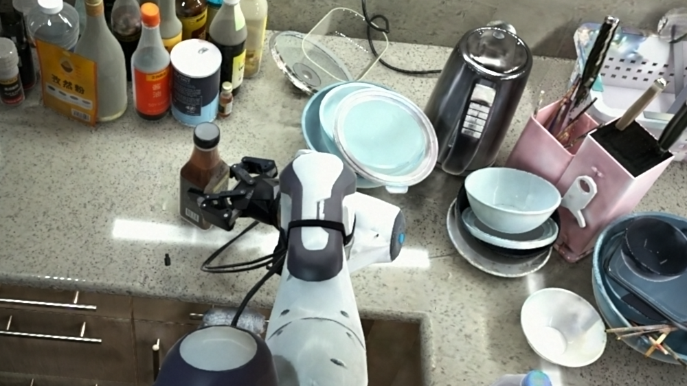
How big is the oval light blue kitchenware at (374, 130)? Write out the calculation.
Physical size ≈ 19.1 cm
Edges: (337, 105), (432, 169)
Size in pixels = √((432 − 337)² + (169 − 105)²) = 115 px
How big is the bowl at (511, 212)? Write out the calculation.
Physical size ≈ 13.6 cm
Edges: (467, 193), (555, 208)
Size in pixels = √((555 − 467)² + (208 − 193)²) = 89 px
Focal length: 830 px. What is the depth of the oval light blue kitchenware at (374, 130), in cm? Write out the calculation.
Depth = focal length × physical size ÷ size in pixels = 830 × 19.1 ÷ 115 = 137.9 cm
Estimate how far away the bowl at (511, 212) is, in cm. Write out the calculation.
Depth = focal length × physical size ÷ size in pixels = 830 × 13.6 ÷ 89 = 126.8 cm
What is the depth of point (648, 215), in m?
1.342
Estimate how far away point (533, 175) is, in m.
1.390
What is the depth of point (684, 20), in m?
1.531
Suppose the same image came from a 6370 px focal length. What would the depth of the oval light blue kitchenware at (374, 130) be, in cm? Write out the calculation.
Depth = focal length × physical size ÷ size in pixels = 6370 × 19.1 ÷ 115 = 1058.0 cm
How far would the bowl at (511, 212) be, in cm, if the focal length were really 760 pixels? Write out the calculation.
Depth = focal length × physical size ÷ size in pixels = 760 × 13.6 ÷ 89 = 116.1 cm
